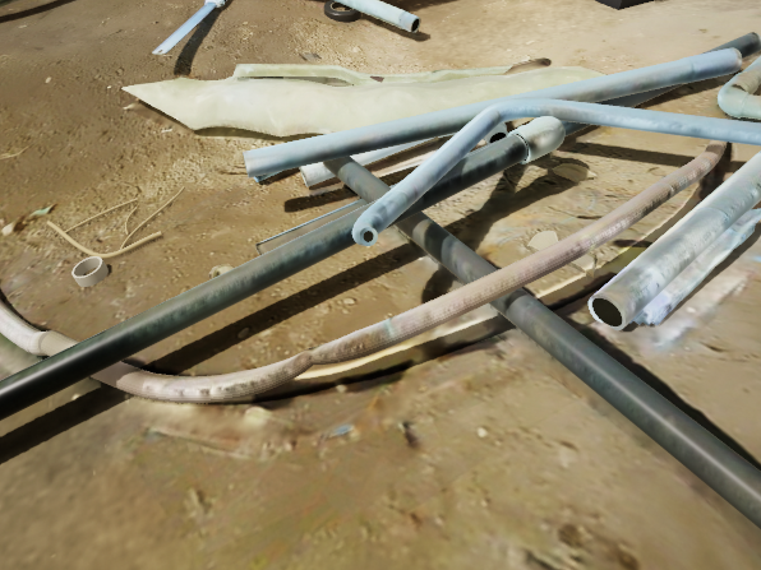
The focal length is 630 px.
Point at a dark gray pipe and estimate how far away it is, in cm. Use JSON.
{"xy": [1, 394], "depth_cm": 50.1}
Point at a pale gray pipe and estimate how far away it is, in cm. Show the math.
Position in the image: (636, 292)
Opposite edges: (713, 190), (751, 234)
Size in the image = sqrt((751 - 713)^2 + (234 - 190)^2) = 58 px
Real size: about 5.3 cm
Distance from the camera = focal length * real size / size in the image = 630 * 5.3 / 58 = 57.6 cm
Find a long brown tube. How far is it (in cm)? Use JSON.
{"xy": [208, 392], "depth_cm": 52.3}
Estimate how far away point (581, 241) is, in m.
0.54
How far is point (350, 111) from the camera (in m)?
0.88
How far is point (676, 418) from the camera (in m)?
0.43
